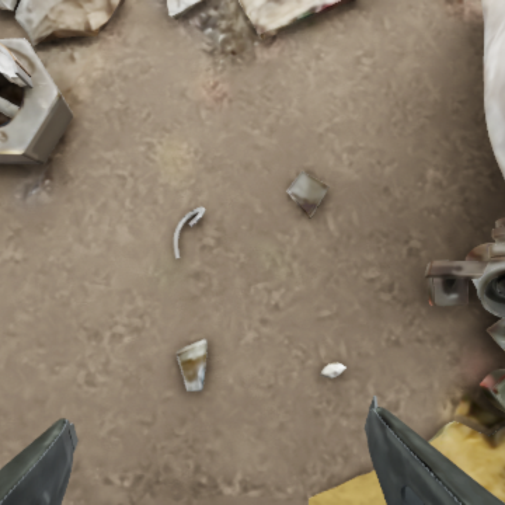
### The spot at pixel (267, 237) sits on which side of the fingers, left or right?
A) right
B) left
A

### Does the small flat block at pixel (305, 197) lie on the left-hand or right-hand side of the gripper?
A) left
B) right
B

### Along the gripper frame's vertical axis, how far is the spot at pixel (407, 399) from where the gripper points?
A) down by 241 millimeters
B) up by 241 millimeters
A

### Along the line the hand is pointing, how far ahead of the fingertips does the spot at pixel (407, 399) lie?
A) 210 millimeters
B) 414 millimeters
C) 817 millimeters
A

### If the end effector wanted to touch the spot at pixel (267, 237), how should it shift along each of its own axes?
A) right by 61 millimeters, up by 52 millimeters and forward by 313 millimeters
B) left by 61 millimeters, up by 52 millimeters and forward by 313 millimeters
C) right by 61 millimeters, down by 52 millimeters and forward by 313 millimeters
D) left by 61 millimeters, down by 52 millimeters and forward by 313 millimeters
C

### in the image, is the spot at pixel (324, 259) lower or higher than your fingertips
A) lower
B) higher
B

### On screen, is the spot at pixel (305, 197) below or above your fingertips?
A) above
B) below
A

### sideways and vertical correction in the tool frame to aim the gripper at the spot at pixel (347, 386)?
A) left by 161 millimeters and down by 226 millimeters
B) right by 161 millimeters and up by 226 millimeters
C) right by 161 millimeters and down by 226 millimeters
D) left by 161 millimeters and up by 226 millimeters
C

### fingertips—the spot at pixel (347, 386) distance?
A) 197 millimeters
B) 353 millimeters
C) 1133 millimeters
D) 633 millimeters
B

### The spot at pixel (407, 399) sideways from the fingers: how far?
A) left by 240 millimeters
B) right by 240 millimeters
B

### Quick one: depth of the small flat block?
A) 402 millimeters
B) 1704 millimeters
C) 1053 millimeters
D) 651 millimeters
A

